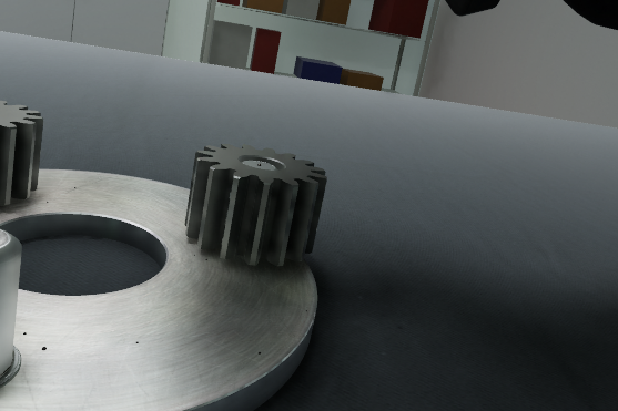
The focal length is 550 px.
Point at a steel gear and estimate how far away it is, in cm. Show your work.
Pixel: (230, 197)
Edge pixels: (189, 192), (319, 218)
Size in the image = √((319 − 189)² + (218 − 192)²) = 133 px
Actual size ≈ 4.1 cm
Depth = focal length × actual size ÷ size in the image = 550 × 4.1 ÷ 133 = 17.0 cm
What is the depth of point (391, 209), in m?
0.263
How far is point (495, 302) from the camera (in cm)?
18.4
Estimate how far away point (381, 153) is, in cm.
38.4
